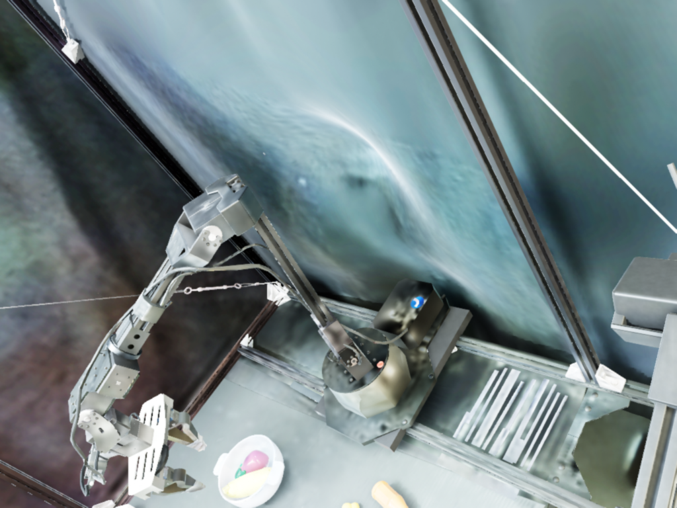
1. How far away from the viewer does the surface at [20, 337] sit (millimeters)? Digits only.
958
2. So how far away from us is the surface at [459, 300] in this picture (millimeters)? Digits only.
1033
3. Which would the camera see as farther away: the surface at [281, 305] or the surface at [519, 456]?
surface at [281, 305]
